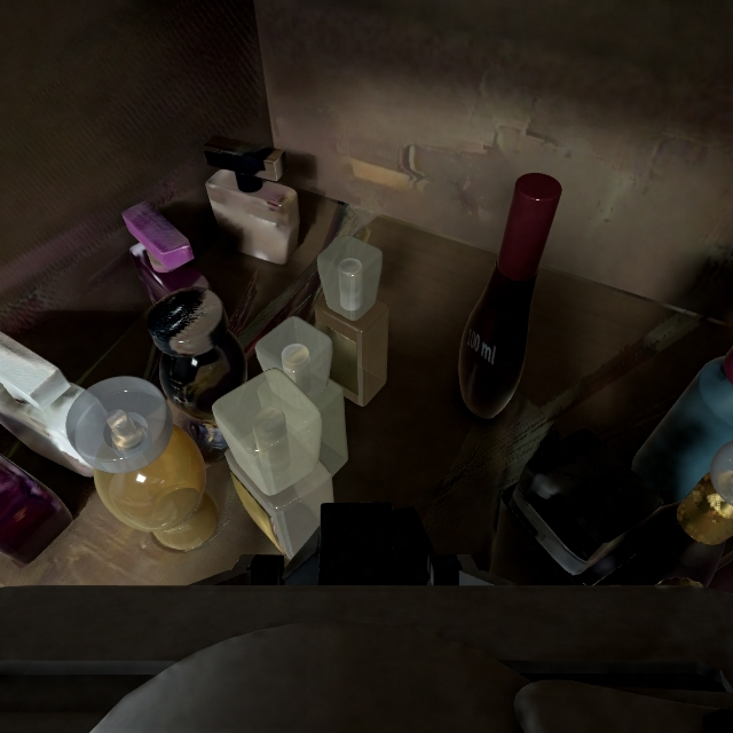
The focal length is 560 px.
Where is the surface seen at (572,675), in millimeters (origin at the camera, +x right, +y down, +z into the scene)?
(41, 61, 111)

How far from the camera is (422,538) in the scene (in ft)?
0.797

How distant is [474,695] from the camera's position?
6.3 cm

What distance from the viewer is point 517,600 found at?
0.137 metres

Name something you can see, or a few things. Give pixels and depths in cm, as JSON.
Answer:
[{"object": "flat bottle", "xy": [235, 201], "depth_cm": 49.0}]

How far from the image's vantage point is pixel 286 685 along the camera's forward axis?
0.060 metres

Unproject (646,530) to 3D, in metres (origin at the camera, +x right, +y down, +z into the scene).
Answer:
(0.138, 0.081, 0.278)

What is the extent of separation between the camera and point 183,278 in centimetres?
42.0

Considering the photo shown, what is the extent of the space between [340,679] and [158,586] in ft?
0.337

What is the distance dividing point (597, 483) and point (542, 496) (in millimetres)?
23

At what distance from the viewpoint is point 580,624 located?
12.6cm

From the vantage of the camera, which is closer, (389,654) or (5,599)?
(389,654)

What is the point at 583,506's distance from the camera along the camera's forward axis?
0.751ft

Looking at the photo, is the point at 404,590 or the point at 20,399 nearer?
the point at 404,590

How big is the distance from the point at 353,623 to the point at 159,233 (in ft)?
1.237

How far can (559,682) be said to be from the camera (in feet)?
0.227

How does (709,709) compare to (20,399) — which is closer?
(709,709)

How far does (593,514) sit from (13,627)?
19.8cm
